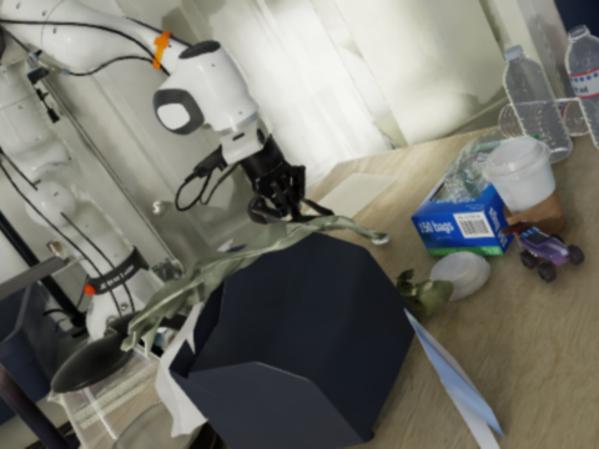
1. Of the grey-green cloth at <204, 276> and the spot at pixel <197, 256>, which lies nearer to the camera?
grey-green cloth at <204, 276>
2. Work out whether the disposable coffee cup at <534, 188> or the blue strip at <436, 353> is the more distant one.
disposable coffee cup
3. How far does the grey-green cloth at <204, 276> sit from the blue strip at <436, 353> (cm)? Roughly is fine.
27
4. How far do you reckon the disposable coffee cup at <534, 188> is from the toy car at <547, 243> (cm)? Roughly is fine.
8
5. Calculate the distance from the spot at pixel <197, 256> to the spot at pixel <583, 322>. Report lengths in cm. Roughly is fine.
158
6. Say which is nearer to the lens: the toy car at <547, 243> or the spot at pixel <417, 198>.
toy car at <547, 243>
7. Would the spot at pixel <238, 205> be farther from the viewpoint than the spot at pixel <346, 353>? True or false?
True
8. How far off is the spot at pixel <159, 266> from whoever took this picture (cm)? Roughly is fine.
177
